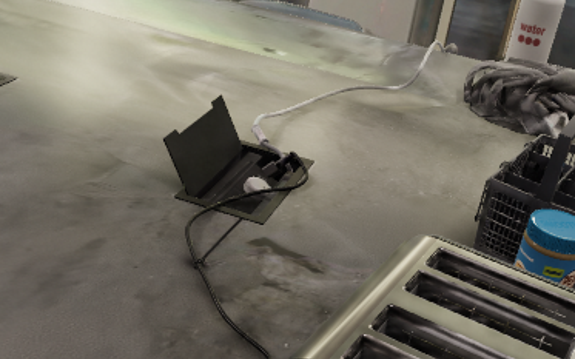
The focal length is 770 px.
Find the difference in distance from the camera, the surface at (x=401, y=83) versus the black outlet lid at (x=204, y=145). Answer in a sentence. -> Seen from the camera, the surface at (x=401, y=83) lies further off than the black outlet lid at (x=204, y=145) by about 0.49 m.
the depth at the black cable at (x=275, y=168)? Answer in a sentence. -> The black cable at (x=275, y=168) appears at a camera distance of 1.22 m.
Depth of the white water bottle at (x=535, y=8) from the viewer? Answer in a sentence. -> From where the picture was taken, the white water bottle at (x=535, y=8) is about 1.65 m away.
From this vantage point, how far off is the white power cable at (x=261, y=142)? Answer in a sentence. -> The distance between the lens and the white power cable at (x=261, y=142) is 1.25 m.
